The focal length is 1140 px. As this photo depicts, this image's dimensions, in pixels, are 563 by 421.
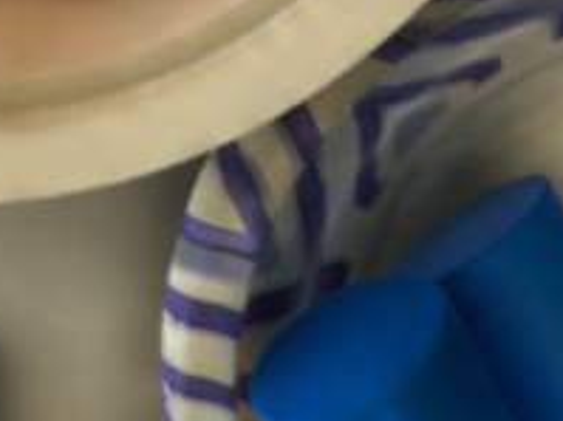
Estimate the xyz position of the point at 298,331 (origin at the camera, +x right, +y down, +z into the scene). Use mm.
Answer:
(2, 17, 159)

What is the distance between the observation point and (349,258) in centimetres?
18.5

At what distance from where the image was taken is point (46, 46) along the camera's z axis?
0.154 meters

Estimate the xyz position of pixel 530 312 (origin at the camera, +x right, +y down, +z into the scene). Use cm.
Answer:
(3.5, 1.4, 15.8)

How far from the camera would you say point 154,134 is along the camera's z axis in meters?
0.129

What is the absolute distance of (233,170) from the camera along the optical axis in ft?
0.502

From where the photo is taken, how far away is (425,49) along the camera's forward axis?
0.155 meters

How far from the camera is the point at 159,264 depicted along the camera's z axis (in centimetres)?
19.6

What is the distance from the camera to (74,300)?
7.82 inches

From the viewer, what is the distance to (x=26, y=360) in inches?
7.94

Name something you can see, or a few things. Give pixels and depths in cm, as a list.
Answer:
- blue cylinder (389, 399): 13.8 cm
